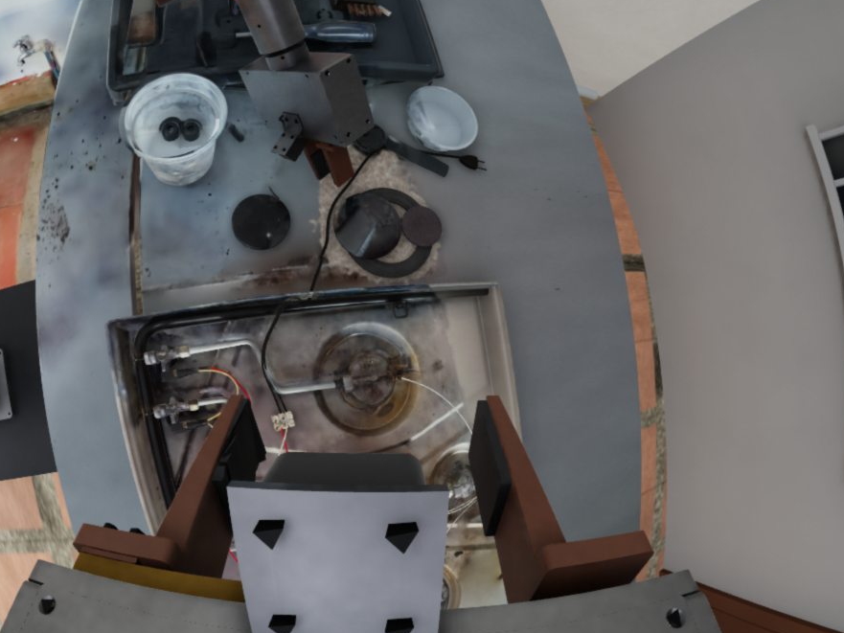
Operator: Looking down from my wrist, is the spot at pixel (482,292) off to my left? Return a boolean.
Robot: False
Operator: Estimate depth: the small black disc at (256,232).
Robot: 19.1 in.
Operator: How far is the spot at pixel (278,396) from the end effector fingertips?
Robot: 13.7 in.
